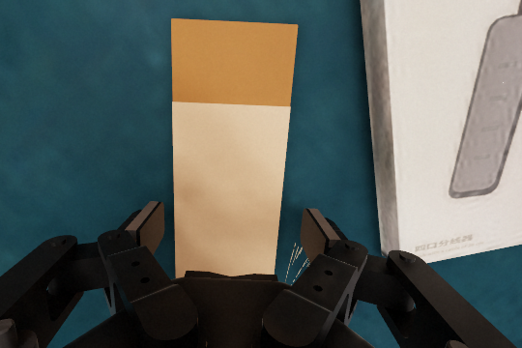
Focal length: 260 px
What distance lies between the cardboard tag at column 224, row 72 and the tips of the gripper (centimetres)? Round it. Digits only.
8

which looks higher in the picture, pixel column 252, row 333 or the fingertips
the fingertips

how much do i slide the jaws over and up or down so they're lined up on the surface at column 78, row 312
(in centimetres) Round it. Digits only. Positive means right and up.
-11, -8

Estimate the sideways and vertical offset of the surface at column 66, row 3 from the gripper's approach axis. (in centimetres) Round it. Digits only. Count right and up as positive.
-9, 12

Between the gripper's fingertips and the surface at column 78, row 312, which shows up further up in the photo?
the gripper's fingertips

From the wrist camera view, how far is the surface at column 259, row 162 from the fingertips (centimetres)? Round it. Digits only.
4

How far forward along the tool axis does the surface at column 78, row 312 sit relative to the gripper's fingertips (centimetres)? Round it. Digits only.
1

